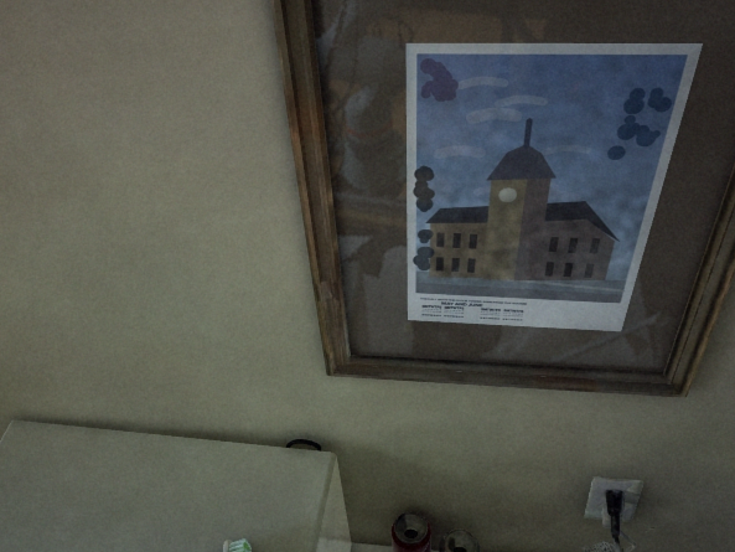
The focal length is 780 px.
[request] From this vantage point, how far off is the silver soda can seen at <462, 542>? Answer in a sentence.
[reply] The silver soda can seen at <462, 542> appears at a camera distance of 1235 mm.
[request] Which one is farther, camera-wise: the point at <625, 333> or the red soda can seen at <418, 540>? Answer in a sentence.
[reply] Of the point at <625, 333> and the red soda can seen at <418, 540>, the camera is farther from the red soda can seen at <418, 540>.
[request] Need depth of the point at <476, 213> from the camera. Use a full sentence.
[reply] The distance from the camera to the point at <476, 213> comes out to 817 mm.
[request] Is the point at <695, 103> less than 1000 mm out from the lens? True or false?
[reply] true
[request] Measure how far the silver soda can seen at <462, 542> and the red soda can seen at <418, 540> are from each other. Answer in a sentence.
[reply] The direct distance between the silver soda can seen at <462, 542> and the red soda can seen at <418, 540> works out to 71 mm.
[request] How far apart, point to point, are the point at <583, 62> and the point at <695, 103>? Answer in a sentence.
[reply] The real-world distance between the point at <583, 62> and the point at <695, 103> is approximately 111 mm.
